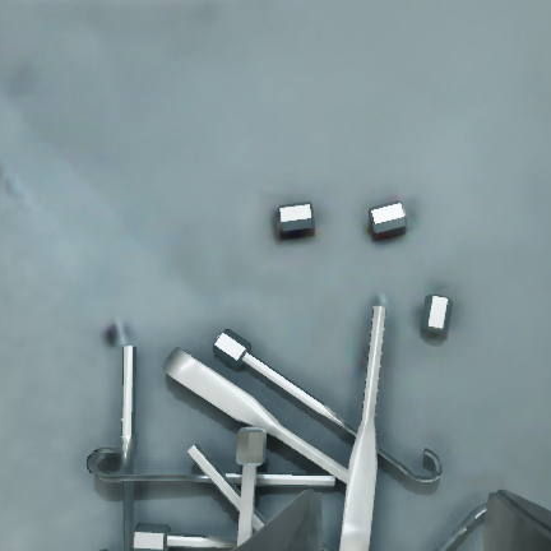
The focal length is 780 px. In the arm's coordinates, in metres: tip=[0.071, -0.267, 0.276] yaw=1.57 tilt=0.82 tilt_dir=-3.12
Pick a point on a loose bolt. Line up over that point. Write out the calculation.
Loose bolt: at (162, 538)
Spot straight below the gripper: (378, 462)
Offset right in the picture ≈ -0.081 m
Offset up in the picture ≈ -0.028 m
Picture right, in the arm's axes = (cos(yaw), sin(yaw)) = (cos(1.57), sin(1.57)) = (0.001, 1.000)
Picture up, in the arm's axes = (-sin(yaw), cos(yaw)) = (-1.000, 0.001)
Move = offset right * picture right + offset up * picture up = -0.081 * (0.001, 1.000) + (-0.028) * (-1.000, 0.001) = (0.028, -0.081) m
New position = tip + move = (0.071, -0.267) + (0.028, -0.081) = (0.099, -0.348) m
Distance to move = sqrt(0.028^2 + (-0.081)^2) = 0.086 m
Lined up before moving (within 0.02 m)? 0.086 >= 0.02, so no
